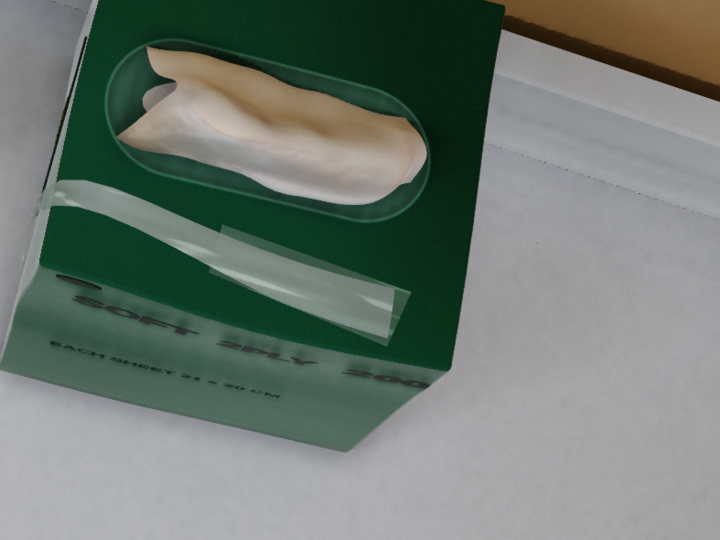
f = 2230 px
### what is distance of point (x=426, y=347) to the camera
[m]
0.60

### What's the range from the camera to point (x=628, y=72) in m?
0.72

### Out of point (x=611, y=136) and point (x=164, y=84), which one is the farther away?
point (x=611, y=136)

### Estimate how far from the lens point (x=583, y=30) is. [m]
0.73

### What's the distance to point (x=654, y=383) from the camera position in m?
0.75

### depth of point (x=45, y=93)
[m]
0.72

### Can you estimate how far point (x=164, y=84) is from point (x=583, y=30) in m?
0.18

